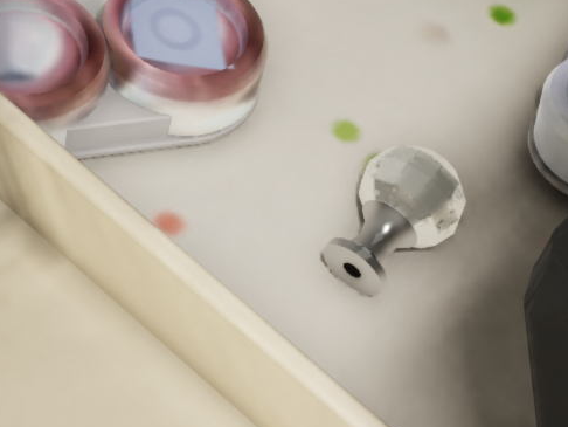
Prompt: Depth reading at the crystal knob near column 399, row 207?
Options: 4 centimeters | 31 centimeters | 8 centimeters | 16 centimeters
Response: 31 centimeters

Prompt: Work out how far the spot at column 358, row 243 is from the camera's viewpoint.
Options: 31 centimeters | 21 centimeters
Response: 31 centimeters

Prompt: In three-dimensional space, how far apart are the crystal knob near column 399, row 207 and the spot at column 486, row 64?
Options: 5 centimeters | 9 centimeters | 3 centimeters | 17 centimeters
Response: 5 centimeters

